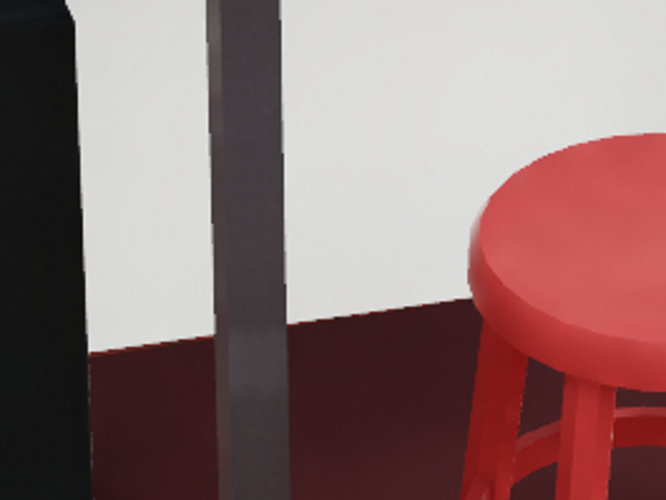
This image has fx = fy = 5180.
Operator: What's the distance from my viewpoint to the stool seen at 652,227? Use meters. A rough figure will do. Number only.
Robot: 3.8
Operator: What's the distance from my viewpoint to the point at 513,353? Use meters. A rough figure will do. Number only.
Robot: 3.9
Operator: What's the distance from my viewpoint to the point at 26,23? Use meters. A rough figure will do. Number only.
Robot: 3.9
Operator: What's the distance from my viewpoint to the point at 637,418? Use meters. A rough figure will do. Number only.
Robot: 4.0
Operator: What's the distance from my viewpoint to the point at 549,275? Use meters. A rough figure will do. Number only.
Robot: 3.7
